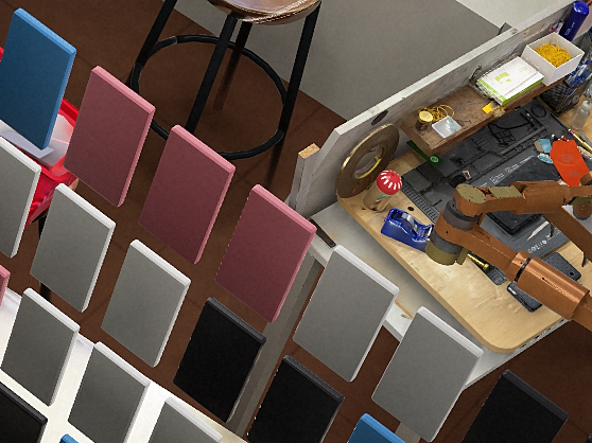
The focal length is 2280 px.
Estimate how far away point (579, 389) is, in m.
5.49
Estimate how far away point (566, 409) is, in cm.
544.2
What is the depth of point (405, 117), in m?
4.58
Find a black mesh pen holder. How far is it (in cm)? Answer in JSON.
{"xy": [567, 93], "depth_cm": 484.9}
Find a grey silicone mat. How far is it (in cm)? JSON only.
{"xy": [473, 154], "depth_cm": 474.4}
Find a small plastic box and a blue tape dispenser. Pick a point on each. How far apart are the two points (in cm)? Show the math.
Small plastic box: pixel (446, 130), depth ≈ 456.3 cm
Blue tape dispenser: pixel (415, 233), depth ≈ 455.3 cm
Offset across the image ≈ 21.5 cm
Depth offset = 456.3 - 455.3 = 1.0 cm
Total distance = √(offset across the image² + depth offset²) = √(21.5² + 1.0²) = 21.5 cm
